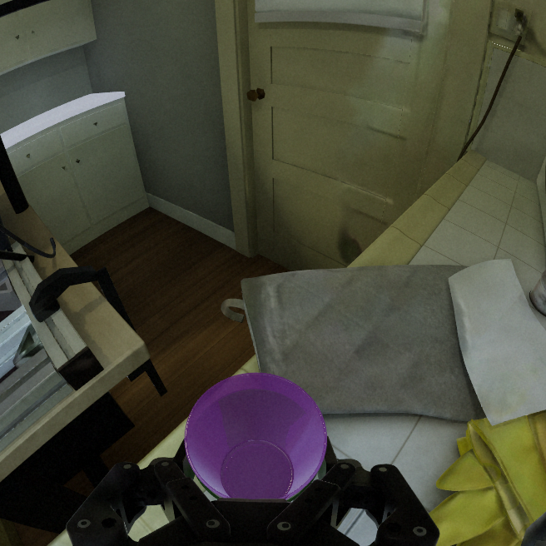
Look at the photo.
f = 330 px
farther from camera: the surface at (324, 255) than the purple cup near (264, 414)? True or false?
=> true
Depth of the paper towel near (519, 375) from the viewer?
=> 9.1 inches
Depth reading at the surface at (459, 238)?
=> 18.9 inches
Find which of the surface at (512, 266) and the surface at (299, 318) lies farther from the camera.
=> the surface at (512, 266)
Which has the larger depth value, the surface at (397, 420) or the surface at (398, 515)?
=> the surface at (397, 420)
